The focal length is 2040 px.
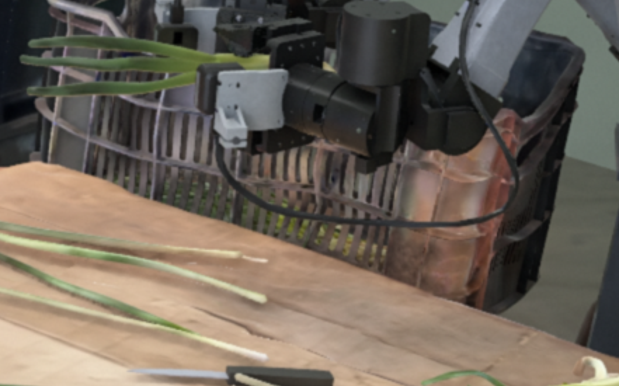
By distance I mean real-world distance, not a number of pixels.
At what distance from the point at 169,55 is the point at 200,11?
0.119m

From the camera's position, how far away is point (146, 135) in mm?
2418

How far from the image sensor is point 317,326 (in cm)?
184.1

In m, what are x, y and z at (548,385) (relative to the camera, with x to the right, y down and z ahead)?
(0.209, 0.169, 1.798)

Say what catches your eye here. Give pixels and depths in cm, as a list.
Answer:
- spring onion leaf (63,285): 181.0 cm
- small knife (315,385): 169.3 cm

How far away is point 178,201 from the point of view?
2.484m

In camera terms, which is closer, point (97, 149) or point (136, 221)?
point (136, 221)

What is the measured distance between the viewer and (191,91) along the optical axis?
2.376m

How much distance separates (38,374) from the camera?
1.634m

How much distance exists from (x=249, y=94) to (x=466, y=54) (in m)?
0.188

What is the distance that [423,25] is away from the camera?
1.717 meters

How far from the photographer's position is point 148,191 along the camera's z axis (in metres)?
2.529

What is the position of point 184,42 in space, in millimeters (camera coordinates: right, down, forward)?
(-124, -149, 2019)

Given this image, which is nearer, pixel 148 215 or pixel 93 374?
pixel 93 374

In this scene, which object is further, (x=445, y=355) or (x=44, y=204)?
(x=44, y=204)

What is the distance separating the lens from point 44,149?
2.485 m

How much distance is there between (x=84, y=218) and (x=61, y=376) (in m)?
0.393

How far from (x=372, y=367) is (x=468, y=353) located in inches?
4.23
